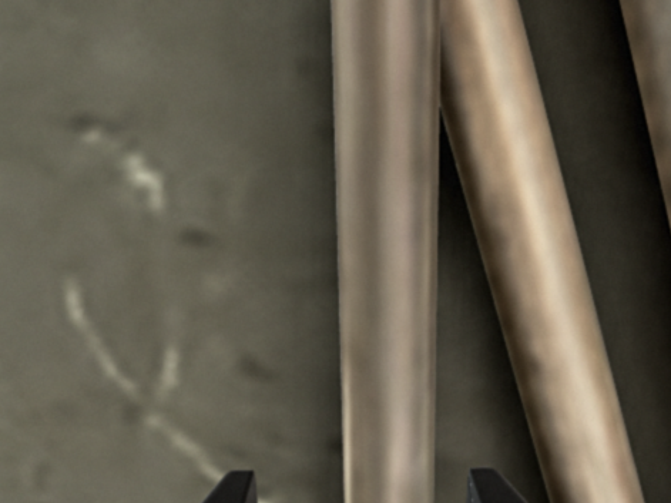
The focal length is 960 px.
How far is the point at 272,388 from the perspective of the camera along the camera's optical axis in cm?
16.1

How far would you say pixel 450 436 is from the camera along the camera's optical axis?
0.159 metres

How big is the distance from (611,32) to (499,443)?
6.7 cm

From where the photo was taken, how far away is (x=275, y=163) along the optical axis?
0.149 metres

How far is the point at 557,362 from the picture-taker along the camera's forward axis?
0.431 feet

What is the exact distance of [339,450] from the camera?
163mm

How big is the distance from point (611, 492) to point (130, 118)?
0.090 meters

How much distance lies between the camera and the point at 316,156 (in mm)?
148

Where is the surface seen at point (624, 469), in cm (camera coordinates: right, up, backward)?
(4.1, -3.1, -13.7)

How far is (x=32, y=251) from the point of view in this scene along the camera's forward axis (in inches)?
6.30

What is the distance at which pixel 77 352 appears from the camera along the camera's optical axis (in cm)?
16.5

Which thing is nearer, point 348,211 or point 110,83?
point 348,211

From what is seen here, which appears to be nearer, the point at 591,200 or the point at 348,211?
the point at 348,211

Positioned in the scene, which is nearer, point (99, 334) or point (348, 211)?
point (348, 211)

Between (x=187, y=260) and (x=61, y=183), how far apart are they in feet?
0.078

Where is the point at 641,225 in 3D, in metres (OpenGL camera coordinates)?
(0.045, 0.004, -0.143)

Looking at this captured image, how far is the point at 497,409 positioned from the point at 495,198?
4.4 cm
